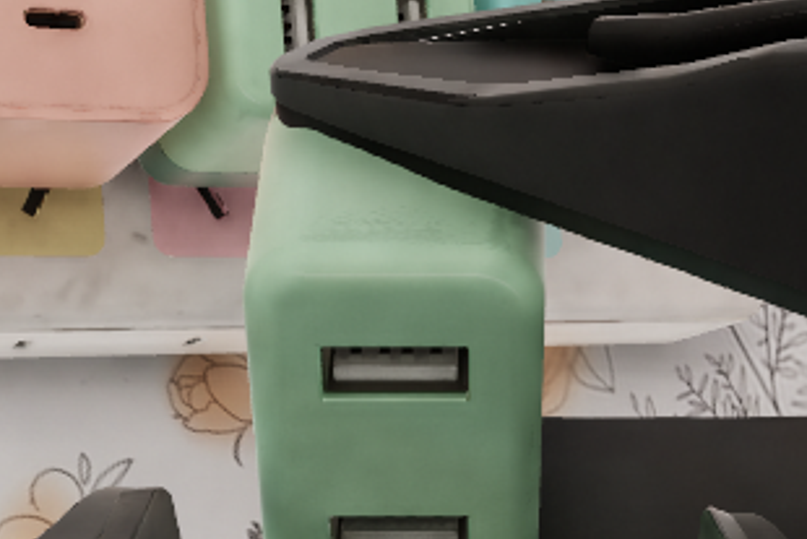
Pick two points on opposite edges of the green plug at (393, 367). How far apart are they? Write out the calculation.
Physical size ≈ 2.5 cm
Opposite edges: (247, 363), (543, 372)
Size in the image = √((543 - 247)² + (372 - 363)²) = 296 px
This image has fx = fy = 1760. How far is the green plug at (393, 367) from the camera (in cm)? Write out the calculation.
Distance from the camera = focal length × physical size / size in the image = 1760 × 2.5 / 296 = 14.9 cm
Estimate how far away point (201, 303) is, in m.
0.288
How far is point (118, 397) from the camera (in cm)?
31.1
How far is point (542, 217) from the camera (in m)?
0.147
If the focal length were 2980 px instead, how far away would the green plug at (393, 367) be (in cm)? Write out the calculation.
Distance from the camera = focal length × physical size / size in the image = 2980 × 2.5 / 296 = 25.2 cm
